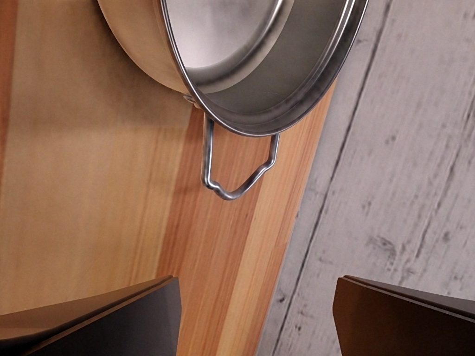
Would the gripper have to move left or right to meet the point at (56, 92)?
Left
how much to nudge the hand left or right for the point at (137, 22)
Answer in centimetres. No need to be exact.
3 centimeters left
